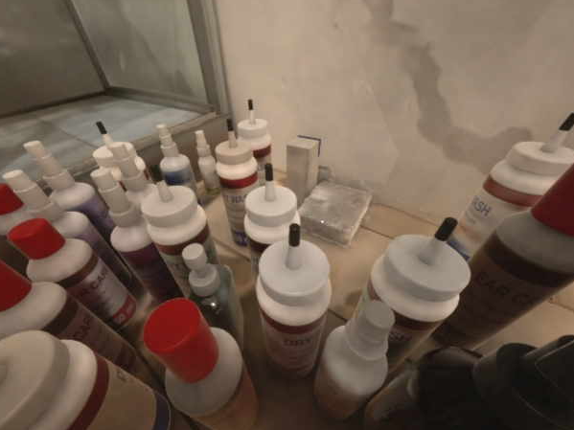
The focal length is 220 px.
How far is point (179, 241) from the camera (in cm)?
18.8
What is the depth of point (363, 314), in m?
0.107
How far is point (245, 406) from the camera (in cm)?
15.1
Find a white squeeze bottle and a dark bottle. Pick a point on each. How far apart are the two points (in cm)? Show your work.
White squeeze bottle: pixel (287, 359), depth ≈ 18.0 cm
Dark bottle: pixel (433, 396), depth ≈ 10.2 cm
Offset in the image plane ≈ 6.7 cm
Depth offset = 18.0 - 10.2 = 7.8 cm
Total distance = √(offset in the image plane² + depth offset²) = √(6.7² + 7.8²) = 10.3 cm
